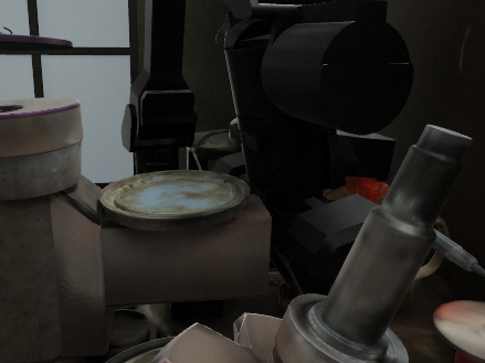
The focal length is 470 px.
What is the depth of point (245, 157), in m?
0.331
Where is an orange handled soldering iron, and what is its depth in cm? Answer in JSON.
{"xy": [441, 241], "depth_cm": 28.5}
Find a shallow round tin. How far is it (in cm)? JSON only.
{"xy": [129, 202], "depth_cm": 27.7}
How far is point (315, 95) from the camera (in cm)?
22.6
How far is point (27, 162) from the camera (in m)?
0.235
